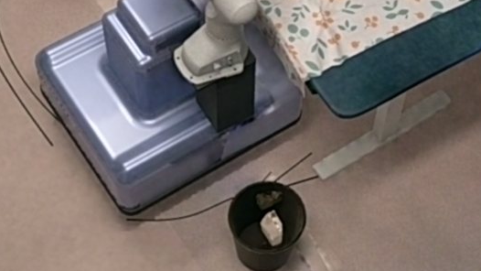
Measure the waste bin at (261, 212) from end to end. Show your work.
True span ≈ 25.3 cm
Edges: (229, 207), (297, 242)
Span in pixels = √((297 − 229)² + (242 − 207)²) = 76 px
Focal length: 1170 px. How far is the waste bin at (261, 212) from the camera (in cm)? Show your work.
Distance = focal length × true span ÷ span in pixels = 1170 × 25.3 ÷ 76 = 389.5 cm
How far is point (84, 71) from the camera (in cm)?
392.4
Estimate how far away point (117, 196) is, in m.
3.847
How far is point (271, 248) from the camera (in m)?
4.074
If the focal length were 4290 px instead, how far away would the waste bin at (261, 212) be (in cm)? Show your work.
Distance = focal length × true span ÷ span in pixels = 4290 × 25.3 ÷ 76 = 1428.1 cm
